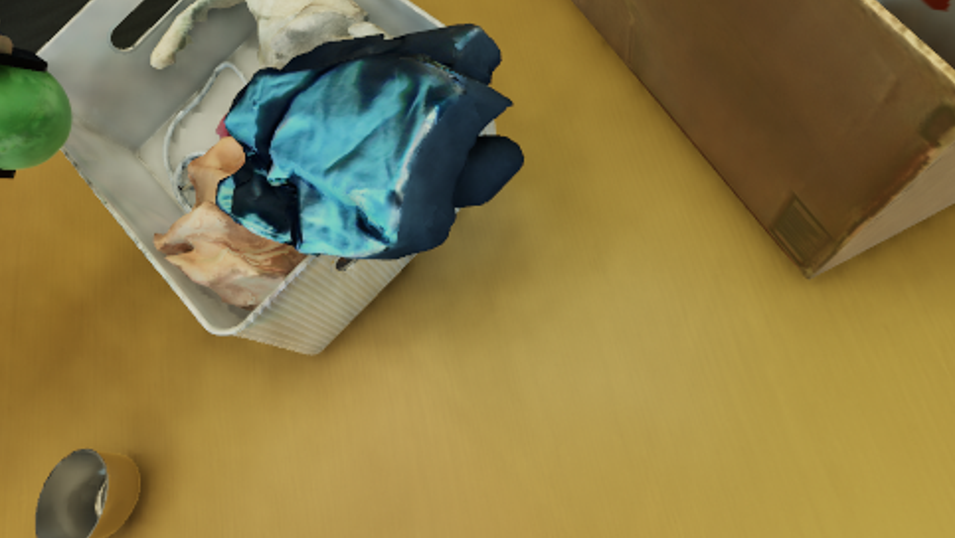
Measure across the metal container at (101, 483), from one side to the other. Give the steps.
Physical size: about 8.2 cm
Edge pixels: (63, 457), (103, 537)
Size in the image = sqrt((103 - 63)^2 + (537 - 457)^2) = 89 px
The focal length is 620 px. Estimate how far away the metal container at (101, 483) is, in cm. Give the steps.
Distance from the camera = focal length * physical size / size in the image = 620 * 8.2 / 89 = 57.1 cm
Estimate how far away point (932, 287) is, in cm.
47.4
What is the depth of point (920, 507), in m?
0.436
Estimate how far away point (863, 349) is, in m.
0.475
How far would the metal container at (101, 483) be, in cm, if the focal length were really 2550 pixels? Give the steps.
Distance from the camera = focal length * physical size / size in the image = 2550 * 8.2 / 89 = 234.9 cm
